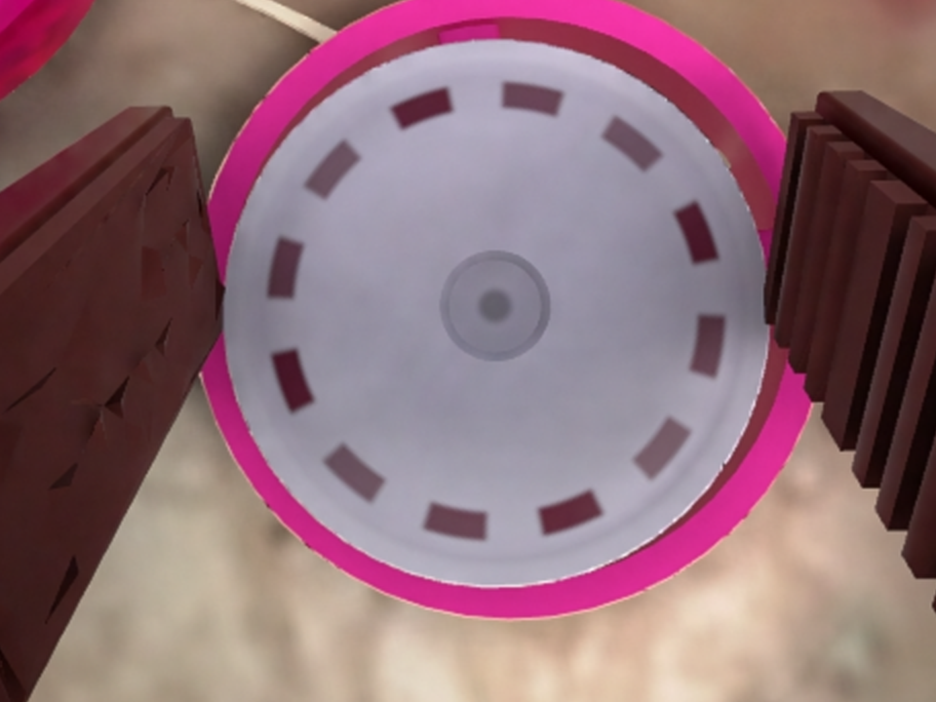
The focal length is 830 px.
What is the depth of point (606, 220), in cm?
7.7
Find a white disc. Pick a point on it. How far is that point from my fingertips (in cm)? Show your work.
Where the fingertips would meet: at (493, 217), depth ≈ 7.7 cm
White disc: at (561, 235), depth ≈ 7.5 cm
Forward = object depth − fingertip depth = 7.5 − 7.7 = -0.2 cm
Right of the fingertips ≈ 0.6 cm
Down from the fingertips ≈ 0.2 cm
Distance = √(forward² + right² + down²) = √((-0.2)² + 0.6² + 0.2²) = 0.7 cm
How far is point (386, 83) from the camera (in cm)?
8.1
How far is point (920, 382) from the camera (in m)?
0.05
